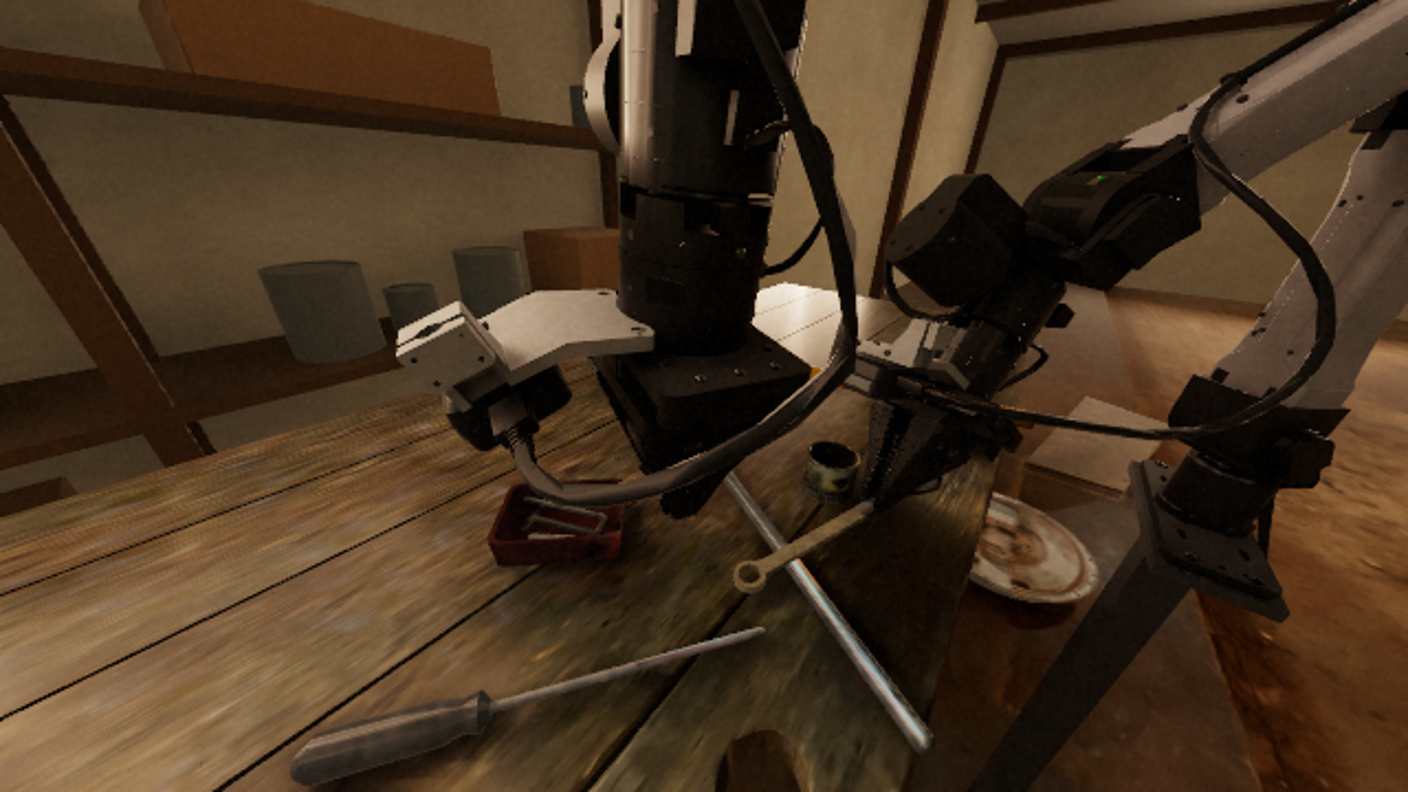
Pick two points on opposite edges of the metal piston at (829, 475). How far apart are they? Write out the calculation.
Actual size ≈ 7.0 cm
Endpoints: (824, 503), (836, 442)
Apparent size = sqrt((836 - 824)^2 + (503 - 442)^2) = 62 px
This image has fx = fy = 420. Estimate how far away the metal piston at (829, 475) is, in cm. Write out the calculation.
Distance = focal length * actual size / apparent size = 420 * 7.0 / 62 = 47.4 cm
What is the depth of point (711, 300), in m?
0.15
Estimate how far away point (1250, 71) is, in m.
0.26
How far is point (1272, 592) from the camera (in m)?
0.34
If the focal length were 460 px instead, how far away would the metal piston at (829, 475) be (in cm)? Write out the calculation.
Distance = focal length * actual size / apparent size = 460 * 7.0 / 62 = 51.9 cm
